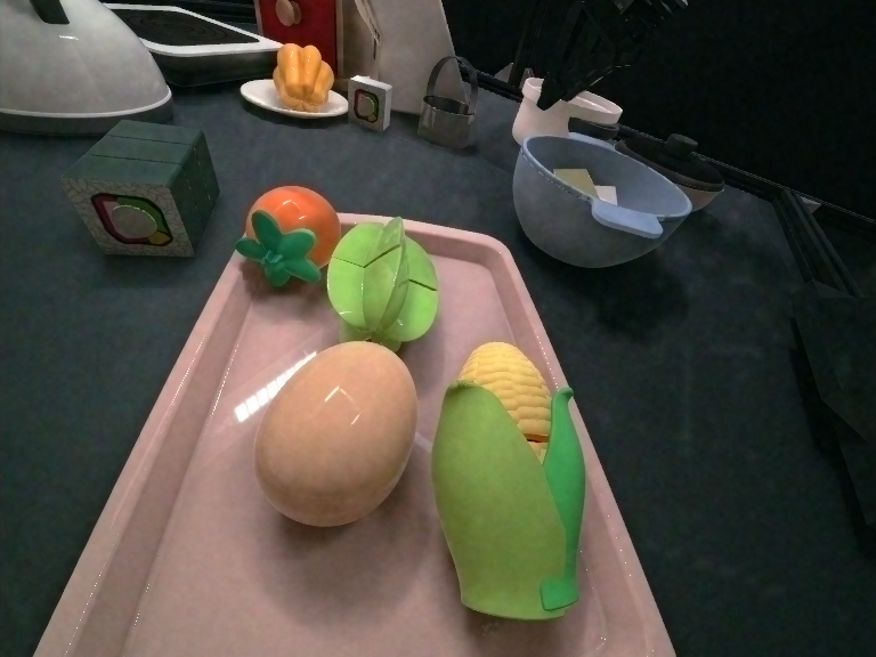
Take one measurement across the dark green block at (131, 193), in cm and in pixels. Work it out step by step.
Real size ≈ 4.3 cm
Edges: (128, 255), (133, 159)
Size in pixels = √((133 − 128)² + (255 − 159)²) = 96 px
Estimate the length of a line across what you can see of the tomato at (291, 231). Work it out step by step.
Real size ≈ 4.7 cm
Edges: (268, 279), (312, 190)
Size in pixels = √((312 − 268)² + (279 − 190)²) = 99 px
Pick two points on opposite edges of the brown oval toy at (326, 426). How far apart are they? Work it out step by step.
Real size ≈ 3.9 cm
Edges: (272, 400), (405, 466)
Size in pixels = √((405 − 272)² + (466 − 400)²) = 148 px
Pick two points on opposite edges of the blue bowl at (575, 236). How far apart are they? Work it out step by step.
Real size ≈ 10.4 cm
Edges: (516, 162), (658, 245)
Size in pixels = √((658 − 516)² + (245 − 162)²) = 164 px
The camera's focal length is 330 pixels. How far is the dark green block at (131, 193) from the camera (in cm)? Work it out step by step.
Depth = focal length × real size / size in pixels = 330 × 4.3 / 96 = 14.8 cm
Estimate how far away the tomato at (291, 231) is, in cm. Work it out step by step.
Depth = focal length × real size / size in pixels = 330 × 4.7 / 99 = 15.7 cm
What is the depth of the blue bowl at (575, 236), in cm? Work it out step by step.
Depth = focal length × real size / size in pixels = 330 × 10.4 / 164 = 20.9 cm
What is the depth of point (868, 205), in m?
0.437
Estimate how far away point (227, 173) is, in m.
0.226
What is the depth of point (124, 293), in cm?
14.5
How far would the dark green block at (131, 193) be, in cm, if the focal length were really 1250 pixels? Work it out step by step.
Depth = focal length × real size / size in pixels = 1250 × 4.3 / 96 = 56.0 cm
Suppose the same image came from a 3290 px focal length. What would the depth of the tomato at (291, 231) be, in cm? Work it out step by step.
Depth = focal length × real size / size in pixels = 3290 × 4.7 / 99 = 156.2 cm
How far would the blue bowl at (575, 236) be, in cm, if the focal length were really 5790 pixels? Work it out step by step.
Depth = focal length × real size / size in pixels = 5790 × 10.4 / 164 = 367.2 cm
